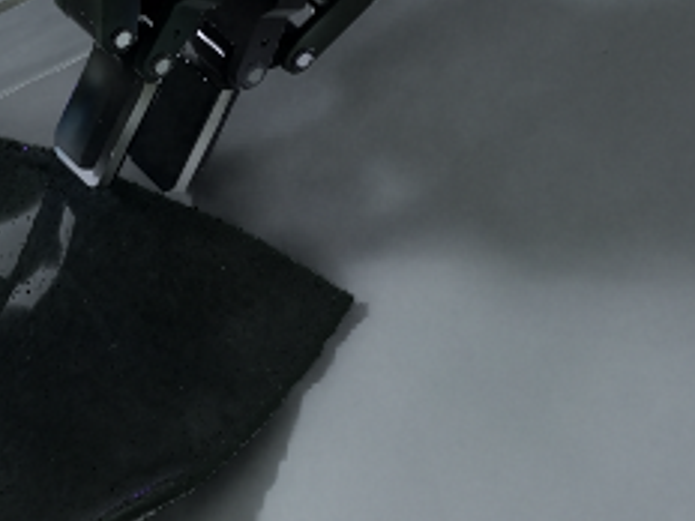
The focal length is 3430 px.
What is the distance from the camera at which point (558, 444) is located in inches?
36.14

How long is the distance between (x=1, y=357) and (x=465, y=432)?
139 millimetres

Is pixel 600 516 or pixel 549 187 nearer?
pixel 600 516

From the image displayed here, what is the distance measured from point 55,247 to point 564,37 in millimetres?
158

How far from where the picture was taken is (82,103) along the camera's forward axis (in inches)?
37.88

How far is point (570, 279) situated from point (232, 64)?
0.116 m

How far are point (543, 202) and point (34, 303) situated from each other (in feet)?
0.484

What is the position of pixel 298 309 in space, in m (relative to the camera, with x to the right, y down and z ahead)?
(-0.014, 0.014, 0.961)

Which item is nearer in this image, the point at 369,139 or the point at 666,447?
the point at 666,447

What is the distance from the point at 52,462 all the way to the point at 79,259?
0.061 m

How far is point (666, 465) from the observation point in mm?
904

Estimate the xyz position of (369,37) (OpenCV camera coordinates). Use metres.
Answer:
(0.007, -0.066, 1.013)

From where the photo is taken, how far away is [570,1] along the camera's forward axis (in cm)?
99.7

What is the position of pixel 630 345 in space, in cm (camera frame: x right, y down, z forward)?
(7.6, 2.3, 92.8)

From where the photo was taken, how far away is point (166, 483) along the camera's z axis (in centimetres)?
93.2

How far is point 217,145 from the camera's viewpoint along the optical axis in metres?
1.008

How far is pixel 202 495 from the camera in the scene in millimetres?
943

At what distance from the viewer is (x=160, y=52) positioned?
94.8cm

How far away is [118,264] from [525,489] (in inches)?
5.46

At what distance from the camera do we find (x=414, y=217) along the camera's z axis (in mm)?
973

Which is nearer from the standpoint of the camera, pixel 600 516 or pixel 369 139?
pixel 600 516
